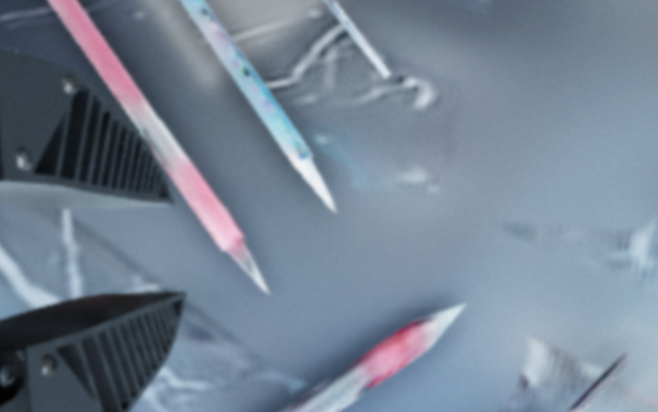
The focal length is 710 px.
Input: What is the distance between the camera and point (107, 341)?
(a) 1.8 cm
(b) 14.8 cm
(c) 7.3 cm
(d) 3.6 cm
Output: b
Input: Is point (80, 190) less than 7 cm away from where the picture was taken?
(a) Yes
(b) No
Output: b
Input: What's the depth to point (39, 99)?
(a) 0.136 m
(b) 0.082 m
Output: a
